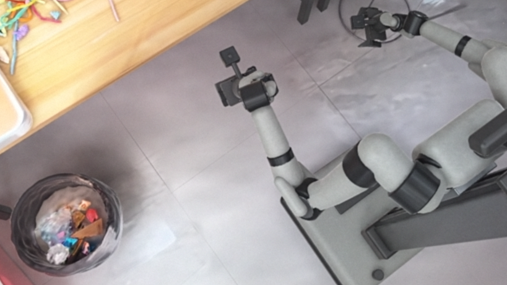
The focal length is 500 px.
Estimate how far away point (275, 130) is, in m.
1.17
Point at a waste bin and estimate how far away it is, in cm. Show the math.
Location: (53, 225)
Edges: (66, 172), (66, 276)
Apparent size = 276 - 172 = 104 px
Real size ≈ 34.8 cm
Distance from the camera = focal length * real size / apparent size = 500 * 34.8 / 104 = 167.3 cm
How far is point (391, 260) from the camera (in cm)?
187.8
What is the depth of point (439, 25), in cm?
145.9
